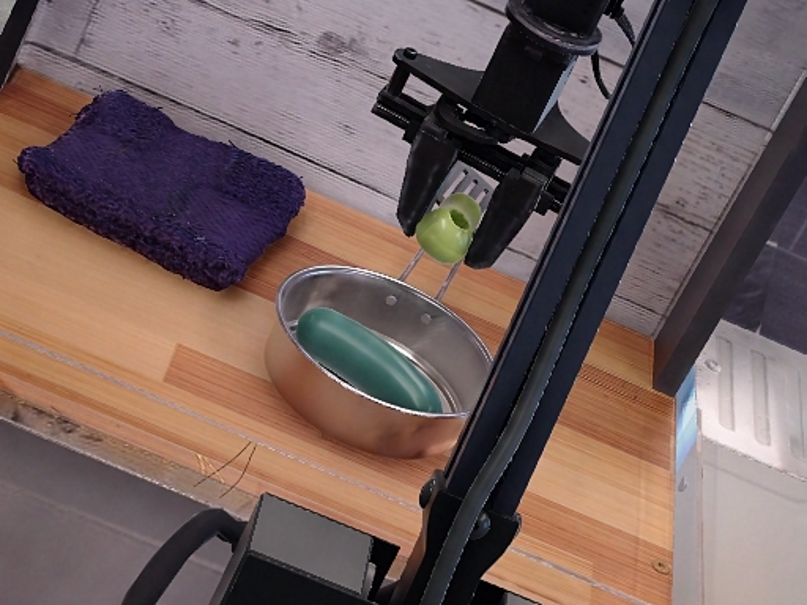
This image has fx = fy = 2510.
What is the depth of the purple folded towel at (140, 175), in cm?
108.8
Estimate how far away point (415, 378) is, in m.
1.021
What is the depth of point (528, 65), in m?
0.987
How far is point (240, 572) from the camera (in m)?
0.675
